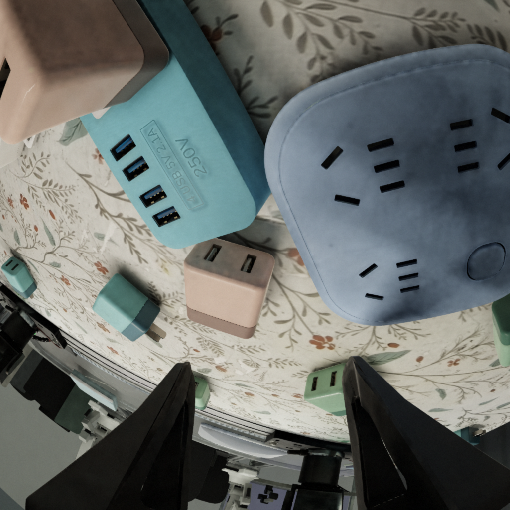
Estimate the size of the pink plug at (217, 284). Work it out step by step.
Physical size ≈ 3.9 cm
Opposite edges: (184, 275), (265, 298)
Apparent size = √((265 - 184)² + (298 - 275)²) = 84 px
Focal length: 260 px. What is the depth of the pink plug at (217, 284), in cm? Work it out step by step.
Distance = focal length × physical size / apparent size = 260 × 3.9 / 84 = 12.1 cm
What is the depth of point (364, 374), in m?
0.08
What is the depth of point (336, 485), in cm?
28.8
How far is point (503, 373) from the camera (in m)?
0.14
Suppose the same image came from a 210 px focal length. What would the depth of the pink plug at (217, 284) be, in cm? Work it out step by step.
Distance = focal length × physical size / apparent size = 210 × 3.9 / 84 = 9.8 cm
